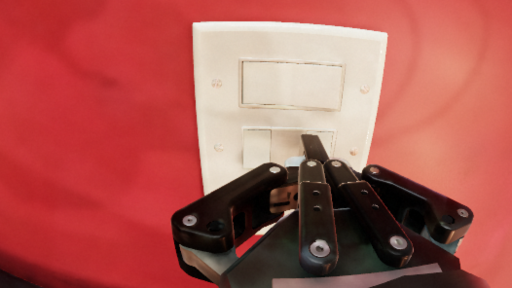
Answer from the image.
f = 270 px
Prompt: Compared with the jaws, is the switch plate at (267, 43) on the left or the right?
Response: left

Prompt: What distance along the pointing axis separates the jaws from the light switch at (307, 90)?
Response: 6 mm

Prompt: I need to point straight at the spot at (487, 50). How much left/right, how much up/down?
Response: right by 150 mm; up by 78 mm

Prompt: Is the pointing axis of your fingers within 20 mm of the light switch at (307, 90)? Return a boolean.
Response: false

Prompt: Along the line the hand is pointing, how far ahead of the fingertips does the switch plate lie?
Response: 9 mm

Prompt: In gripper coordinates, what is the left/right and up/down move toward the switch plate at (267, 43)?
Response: left by 26 mm; up by 65 mm

